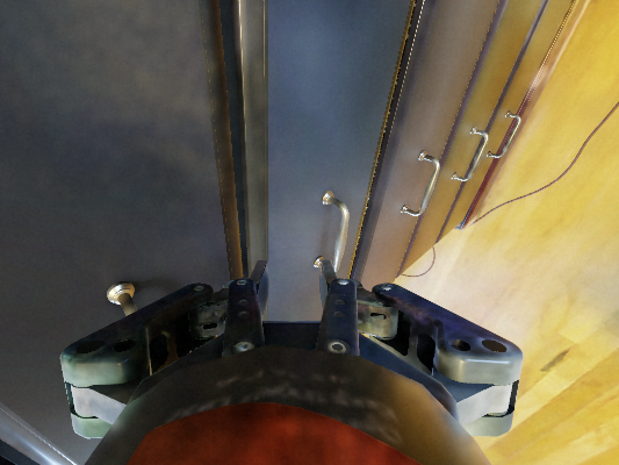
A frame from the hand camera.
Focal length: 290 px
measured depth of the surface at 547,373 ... 1.083 meters
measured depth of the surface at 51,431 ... 0.205 meters
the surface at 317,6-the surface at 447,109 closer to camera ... the surface at 317,6
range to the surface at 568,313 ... 0.962 meters
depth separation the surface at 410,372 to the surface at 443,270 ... 1.141 meters
